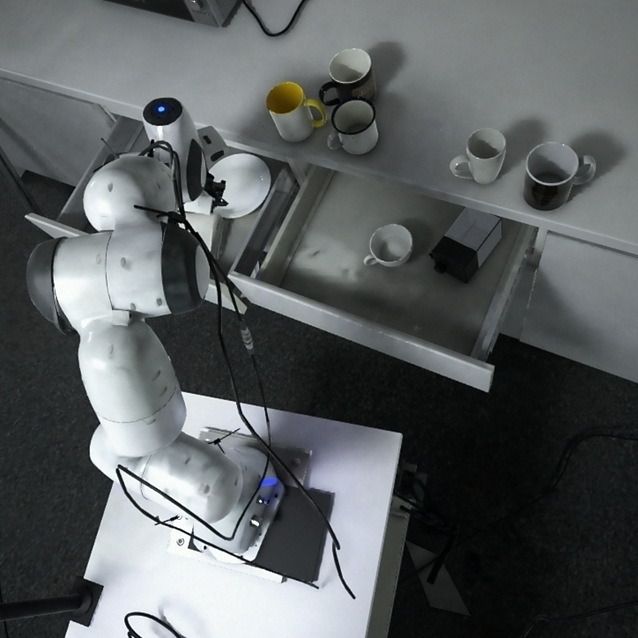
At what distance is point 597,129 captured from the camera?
3.810 ft

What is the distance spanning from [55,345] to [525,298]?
1.787m

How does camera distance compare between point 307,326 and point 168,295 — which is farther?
point 307,326

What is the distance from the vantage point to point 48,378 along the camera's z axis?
2.320m

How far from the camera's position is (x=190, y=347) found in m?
2.222

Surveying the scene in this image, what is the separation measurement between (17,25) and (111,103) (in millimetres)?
454

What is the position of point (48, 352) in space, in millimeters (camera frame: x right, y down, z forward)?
(-1064, 133, 2359)

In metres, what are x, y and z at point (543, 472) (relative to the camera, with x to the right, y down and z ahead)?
(0.680, 0.466, 1.804)

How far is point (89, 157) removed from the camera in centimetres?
199.4

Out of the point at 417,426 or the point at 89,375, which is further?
the point at 417,426

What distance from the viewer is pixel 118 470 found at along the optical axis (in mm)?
830

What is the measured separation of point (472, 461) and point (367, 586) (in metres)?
0.842

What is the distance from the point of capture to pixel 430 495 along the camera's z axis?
1.857m

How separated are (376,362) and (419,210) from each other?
74.4 cm

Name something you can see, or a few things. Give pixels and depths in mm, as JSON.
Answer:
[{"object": "white teacup", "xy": [393, 250], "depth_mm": 1390}, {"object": "white mug", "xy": [287, 96], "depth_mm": 1291}, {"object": "brown mug", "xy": [541, 194], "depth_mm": 1075}, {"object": "black mug", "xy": [359, 74], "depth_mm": 1317}]

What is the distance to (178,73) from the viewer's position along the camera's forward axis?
1468mm

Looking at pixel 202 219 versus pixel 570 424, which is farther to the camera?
pixel 570 424

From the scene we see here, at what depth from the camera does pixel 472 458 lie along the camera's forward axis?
186.4cm
